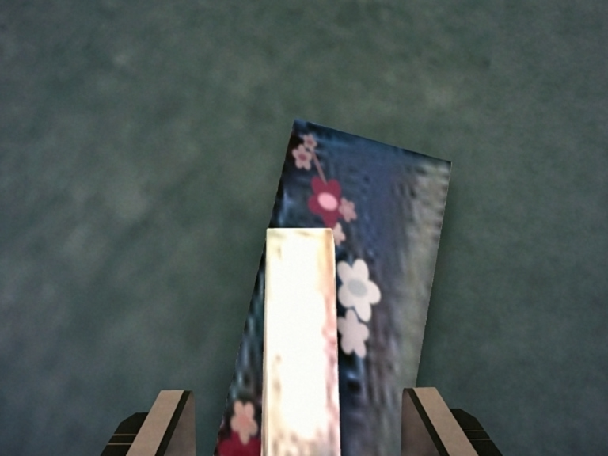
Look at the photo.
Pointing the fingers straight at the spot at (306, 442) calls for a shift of 0.1 inches right and 0.5 inches down.
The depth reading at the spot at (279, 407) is 7.0 inches.
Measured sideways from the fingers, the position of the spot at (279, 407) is 0.2 inches left.
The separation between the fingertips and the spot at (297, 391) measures 1.3 inches.
